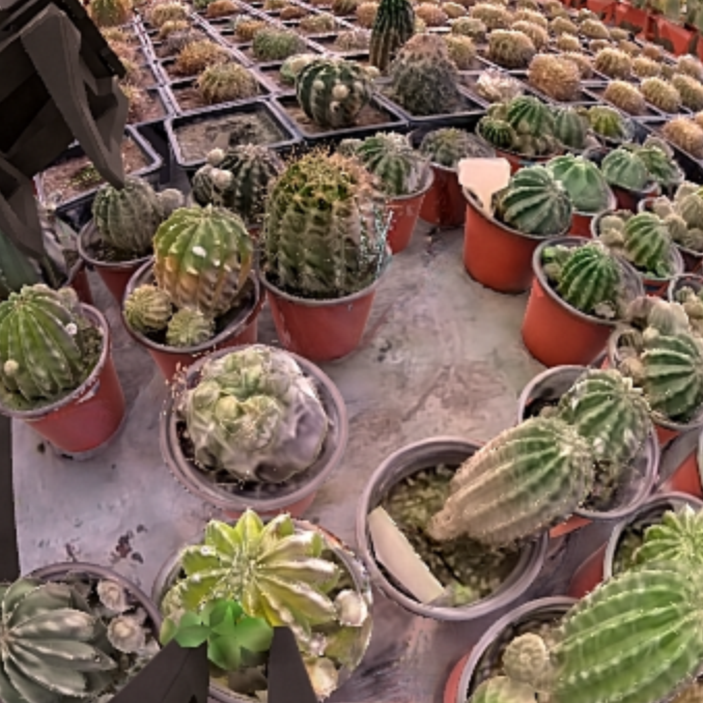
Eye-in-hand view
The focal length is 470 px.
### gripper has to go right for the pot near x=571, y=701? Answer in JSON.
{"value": true}

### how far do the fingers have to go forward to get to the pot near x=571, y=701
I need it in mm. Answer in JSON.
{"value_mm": 42}

